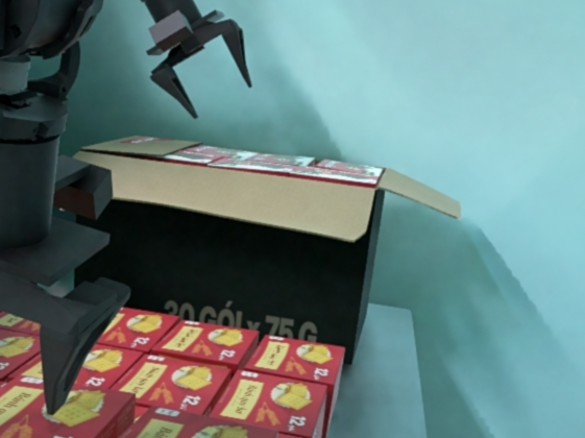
(1) What's the z-distance of point (113,360) from the camera? No need to be exact. Use a full sentence.
Solution: From the lens, point (113,360) is about 72 centimeters away.
(2) Between point (195,248) and point (448,224), what's the distance? No need to be exact. Use a full sentence.
Solution: A straight line from point (195,248) to point (448,224) would be 49 centimeters long.
(3) What depth does the camera see point (530,274) at? No need to be exact. Use a full sentence.
Solution: The camera depth at point (530,274) is 133 centimeters.
